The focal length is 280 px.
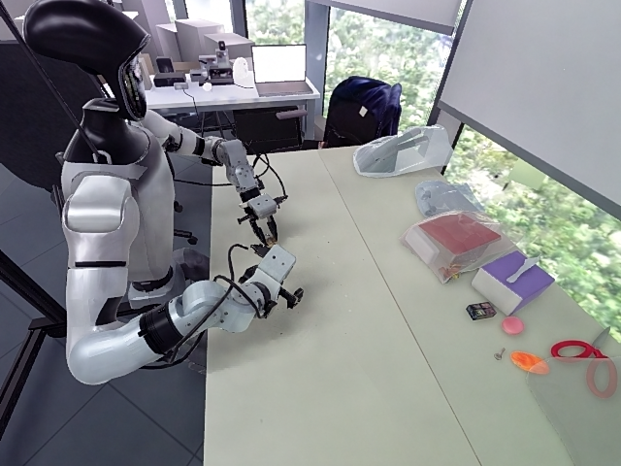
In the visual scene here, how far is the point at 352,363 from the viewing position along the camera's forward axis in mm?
531

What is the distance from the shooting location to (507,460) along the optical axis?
1.420 feet

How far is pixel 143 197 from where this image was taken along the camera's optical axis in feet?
1.491

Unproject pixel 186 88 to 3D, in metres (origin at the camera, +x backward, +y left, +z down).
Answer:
(-1.732, 0.759, -0.884)

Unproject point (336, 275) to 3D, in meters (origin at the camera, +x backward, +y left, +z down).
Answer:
(-0.680, -0.062, 0.102)

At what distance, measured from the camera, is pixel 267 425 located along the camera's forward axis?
45.7 cm

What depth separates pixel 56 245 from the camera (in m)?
1.748

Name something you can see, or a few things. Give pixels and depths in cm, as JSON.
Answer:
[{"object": "small black box", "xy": [479, 311], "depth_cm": 59.9}, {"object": "clear plastic bag", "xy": [411, 144], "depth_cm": 96.5}, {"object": "red scissors", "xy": [560, 345], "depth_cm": 55.7}]

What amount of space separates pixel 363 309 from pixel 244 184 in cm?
38.5

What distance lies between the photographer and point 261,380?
0.506 meters

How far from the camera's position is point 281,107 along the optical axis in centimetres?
184.0

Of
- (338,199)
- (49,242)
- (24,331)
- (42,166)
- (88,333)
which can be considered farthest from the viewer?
(49,242)

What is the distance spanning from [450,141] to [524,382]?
133.3cm

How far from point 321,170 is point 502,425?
822 millimetres

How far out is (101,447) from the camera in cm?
104.0

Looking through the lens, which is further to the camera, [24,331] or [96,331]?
[24,331]

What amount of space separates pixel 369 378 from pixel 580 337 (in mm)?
457

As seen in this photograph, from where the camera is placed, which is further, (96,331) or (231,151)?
(231,151)
